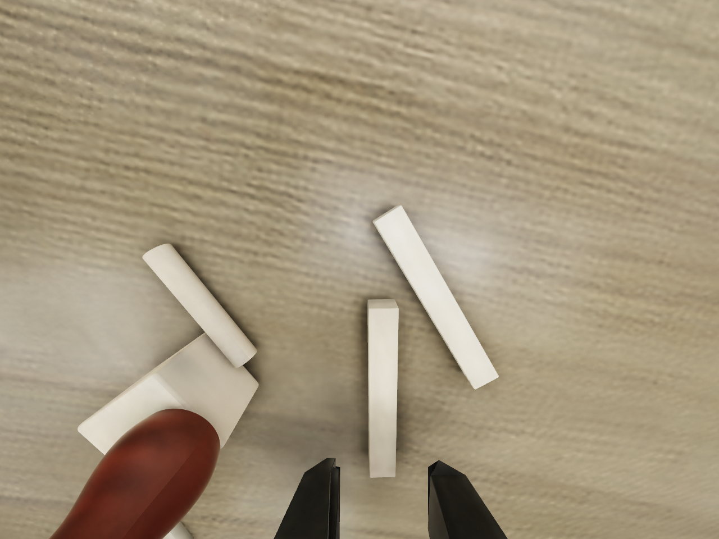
Of the small wooden rod seen at (x=194, y=298) and point (x=672, y=535), is the latter farther from the camera?
Yes
What's the distance from my viewpoint to point (x=215, y=117)? [centimeters]
8.1 centimeters
dist point (x=215, y=117) to the small wooden rod seen at (x=194, y=298)? [centimeters]
5.8 centimeters
camera-to-point (x=650, y=369) minus camera-to-point (x=276, y=69)? [centimeters]
2.3 centimeters
Report the depth value at point (x=171, y=216). [centimeters]
8.7 centimeters
What's the z-distance of point (x=141, y=133) from the camera? [centimeters]
8.1 centimeters
Can you tell how far point (x=31, y=342) is from the camera? [centimeters]
9.6 centimeters
